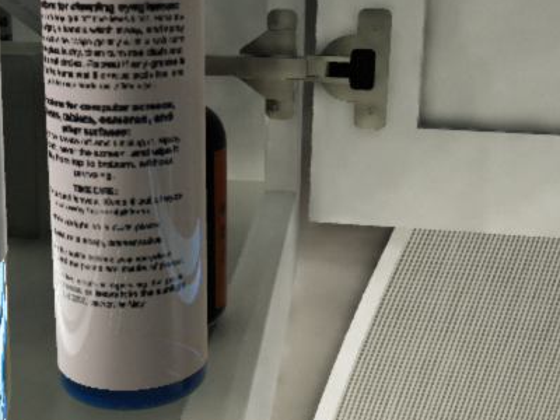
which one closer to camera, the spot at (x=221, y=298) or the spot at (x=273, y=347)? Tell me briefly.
The spot at (x=221, y=298) is closer.
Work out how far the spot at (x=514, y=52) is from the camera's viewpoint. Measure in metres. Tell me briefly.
It's roughly 0.484 meters from the lens.
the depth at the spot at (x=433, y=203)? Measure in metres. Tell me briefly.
Estimated at 0.505 meters.
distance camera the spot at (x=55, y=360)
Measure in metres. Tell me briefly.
That's 0.306 meters.
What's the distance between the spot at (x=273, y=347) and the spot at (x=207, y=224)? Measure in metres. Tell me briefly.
~0.093 meters
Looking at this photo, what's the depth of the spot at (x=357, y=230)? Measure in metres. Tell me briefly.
I'd estimate 0.588 meters.
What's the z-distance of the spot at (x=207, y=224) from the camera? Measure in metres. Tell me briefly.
About 0.313 meters.
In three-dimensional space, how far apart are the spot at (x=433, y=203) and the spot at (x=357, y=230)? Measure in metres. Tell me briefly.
Approximately 0.091 meters.
